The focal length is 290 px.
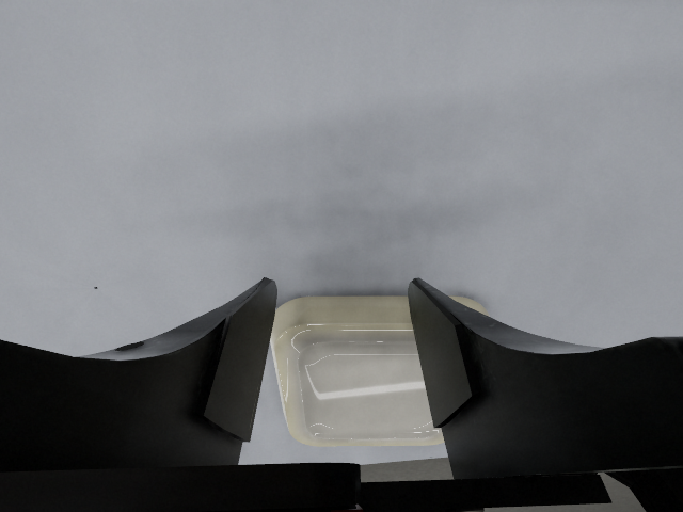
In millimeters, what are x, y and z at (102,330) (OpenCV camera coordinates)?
(-161, 50, 204)

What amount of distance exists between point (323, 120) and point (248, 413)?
12.6 centimetres

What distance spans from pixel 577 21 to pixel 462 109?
0.05m

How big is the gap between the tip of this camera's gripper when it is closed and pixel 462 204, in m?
0.08

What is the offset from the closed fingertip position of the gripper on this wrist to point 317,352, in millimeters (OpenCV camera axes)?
(-15, 51, 43)

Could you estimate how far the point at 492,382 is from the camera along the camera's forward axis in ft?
0.23

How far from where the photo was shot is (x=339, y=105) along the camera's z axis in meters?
0.13

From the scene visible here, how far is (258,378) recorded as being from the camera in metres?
0.12

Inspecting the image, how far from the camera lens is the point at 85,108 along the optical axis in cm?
13.5

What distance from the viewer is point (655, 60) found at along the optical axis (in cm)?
11.9

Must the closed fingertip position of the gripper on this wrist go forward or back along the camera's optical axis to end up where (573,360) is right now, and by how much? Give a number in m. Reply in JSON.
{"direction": "back", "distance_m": 0.097}

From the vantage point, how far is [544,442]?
53 mm

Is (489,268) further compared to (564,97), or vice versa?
(489,268)

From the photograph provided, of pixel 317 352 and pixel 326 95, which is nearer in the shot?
pixel 326 95

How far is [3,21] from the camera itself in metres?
0.12

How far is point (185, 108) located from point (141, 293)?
11.9 cm

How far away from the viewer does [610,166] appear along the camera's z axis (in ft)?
0.47

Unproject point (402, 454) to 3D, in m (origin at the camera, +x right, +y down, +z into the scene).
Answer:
(0.062, 0.197, 0.286)

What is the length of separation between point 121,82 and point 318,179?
9.3 centimetres

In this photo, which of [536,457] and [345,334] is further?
[345,334]

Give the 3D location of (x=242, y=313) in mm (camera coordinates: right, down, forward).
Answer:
(-33, 20, 101)

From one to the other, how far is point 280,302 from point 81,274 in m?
0.12

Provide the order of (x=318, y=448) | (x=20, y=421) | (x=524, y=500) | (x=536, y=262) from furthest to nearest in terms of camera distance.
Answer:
(x=318, y=448)
(x=536, y=262)
(x=524, y=500)
(x=20, y=421)

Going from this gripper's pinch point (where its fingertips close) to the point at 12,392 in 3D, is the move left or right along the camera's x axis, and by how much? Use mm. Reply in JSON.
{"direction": "left", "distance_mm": 38}

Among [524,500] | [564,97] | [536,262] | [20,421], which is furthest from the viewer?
[536,262]

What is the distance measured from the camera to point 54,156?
5.75 inches

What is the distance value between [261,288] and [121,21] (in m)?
0.12
